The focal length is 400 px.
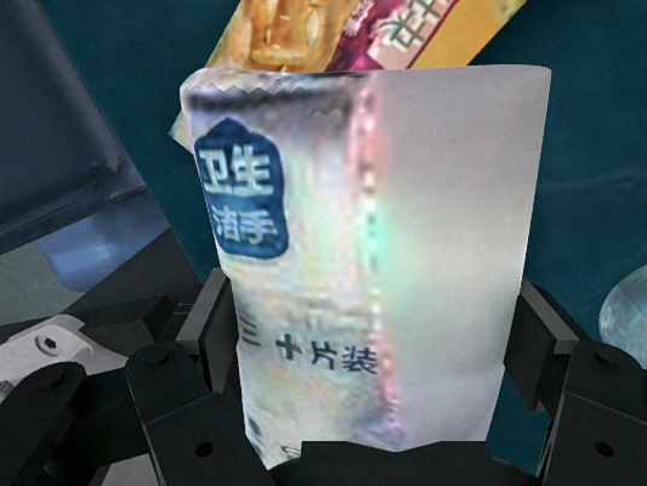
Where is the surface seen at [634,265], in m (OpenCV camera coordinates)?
(0.141, 0.010, 0.178)

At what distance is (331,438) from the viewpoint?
12.8 centimetres

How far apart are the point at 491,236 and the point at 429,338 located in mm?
30

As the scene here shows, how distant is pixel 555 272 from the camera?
0.186 m

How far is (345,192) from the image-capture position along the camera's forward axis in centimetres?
9.0

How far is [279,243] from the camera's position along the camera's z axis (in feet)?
0.326

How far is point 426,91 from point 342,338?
6.4cm

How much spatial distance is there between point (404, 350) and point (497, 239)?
0.037 metres

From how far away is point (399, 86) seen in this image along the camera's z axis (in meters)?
0.086

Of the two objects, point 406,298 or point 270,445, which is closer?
point 406,298

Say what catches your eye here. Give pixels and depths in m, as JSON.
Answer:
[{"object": "white tissue pack", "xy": [406, 283], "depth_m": 0.095}]

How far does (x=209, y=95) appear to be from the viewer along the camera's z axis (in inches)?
3.83

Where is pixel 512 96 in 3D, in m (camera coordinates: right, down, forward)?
(0.039, -0.030, 0.080)

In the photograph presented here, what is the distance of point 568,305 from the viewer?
0.193 meters

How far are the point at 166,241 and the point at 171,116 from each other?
0.243 meters

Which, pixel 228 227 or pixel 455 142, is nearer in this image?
pixel 455 142

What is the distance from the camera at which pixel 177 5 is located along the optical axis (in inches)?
6.50

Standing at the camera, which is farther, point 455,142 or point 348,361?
point 348,361
